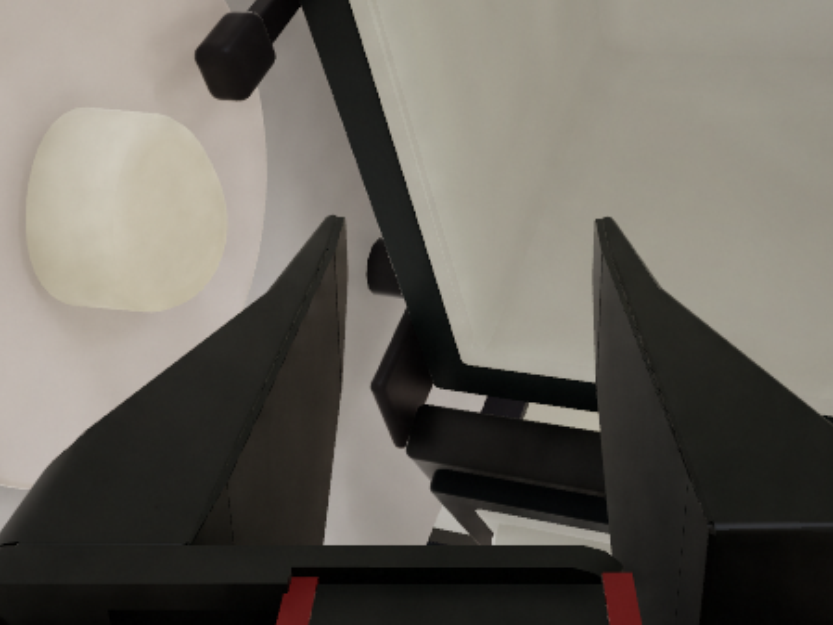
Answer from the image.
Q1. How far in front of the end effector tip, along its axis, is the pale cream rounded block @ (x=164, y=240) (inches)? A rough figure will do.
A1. Close to 4 inches.

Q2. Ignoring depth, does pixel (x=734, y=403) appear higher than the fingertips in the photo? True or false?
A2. False.

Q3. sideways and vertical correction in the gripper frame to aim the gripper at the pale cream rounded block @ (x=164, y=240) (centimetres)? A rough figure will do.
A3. Aligning the claw with the pale cream rounded block @ (x=164, y=240) in the gripper's frame takes 8 centimetres left and 3 centimetres down.

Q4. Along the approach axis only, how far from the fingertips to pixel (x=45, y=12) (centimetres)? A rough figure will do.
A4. Pixel (x=45, y=12): 11 centimetres.

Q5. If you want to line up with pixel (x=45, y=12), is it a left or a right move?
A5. Left, no doubt.

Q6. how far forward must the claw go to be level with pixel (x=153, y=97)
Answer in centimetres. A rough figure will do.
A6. Estimated 15 centimetres.

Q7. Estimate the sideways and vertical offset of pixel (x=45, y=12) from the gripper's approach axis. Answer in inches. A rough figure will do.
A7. The in-plane displacement from the gripper axis to pixel (x=45, y=12) amounts to 4 inches left and 1 inch up.

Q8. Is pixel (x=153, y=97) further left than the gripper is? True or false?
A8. True.

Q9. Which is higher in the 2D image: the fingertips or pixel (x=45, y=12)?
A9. Pixel (x=45, y=12) is higher in the 2D image.

